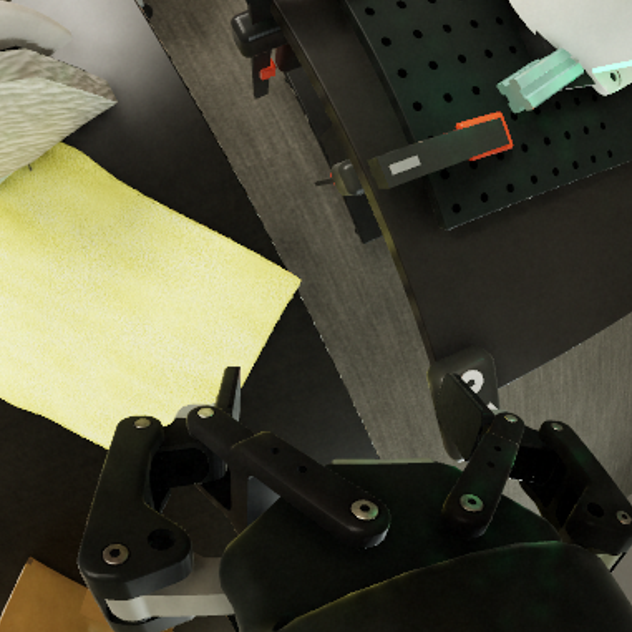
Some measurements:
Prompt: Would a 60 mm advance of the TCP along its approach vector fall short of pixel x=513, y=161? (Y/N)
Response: Y

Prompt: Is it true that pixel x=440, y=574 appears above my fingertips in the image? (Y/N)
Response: N

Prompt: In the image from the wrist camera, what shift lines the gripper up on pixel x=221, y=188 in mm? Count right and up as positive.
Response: [-80, +89]

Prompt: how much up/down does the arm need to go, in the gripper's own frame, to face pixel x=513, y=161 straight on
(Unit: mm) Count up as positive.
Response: +119

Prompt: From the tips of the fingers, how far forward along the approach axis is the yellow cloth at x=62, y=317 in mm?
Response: 227

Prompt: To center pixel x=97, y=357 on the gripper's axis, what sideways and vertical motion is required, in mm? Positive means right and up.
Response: [-234, -87]

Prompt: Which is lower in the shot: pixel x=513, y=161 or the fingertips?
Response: the fingertips

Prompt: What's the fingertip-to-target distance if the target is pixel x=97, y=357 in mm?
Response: 339

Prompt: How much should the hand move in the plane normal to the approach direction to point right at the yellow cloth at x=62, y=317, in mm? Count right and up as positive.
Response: [-271, -37]

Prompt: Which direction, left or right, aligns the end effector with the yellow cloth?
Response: left

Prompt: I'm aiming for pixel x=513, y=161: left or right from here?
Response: right

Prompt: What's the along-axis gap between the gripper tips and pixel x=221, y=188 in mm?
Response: 234

